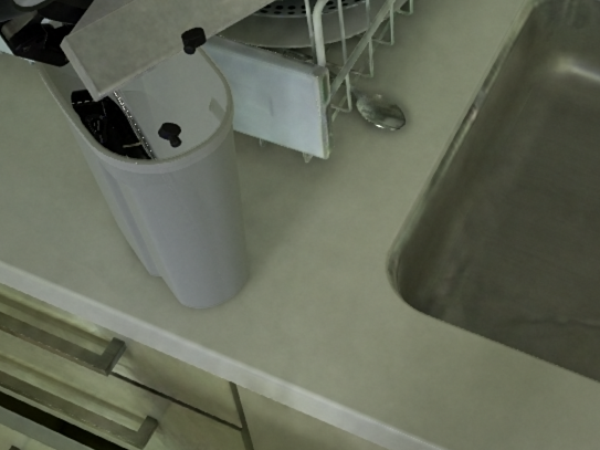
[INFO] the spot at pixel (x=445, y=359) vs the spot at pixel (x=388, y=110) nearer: the spot at pixel (x=445, y=359)
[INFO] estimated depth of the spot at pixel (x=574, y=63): 112.2 centimetres
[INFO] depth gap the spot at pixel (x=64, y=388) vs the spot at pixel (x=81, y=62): 59.3 centimetres
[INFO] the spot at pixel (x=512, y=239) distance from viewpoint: 102.7 centimetres
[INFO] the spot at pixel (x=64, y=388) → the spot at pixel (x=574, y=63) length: 64.8 centimetres
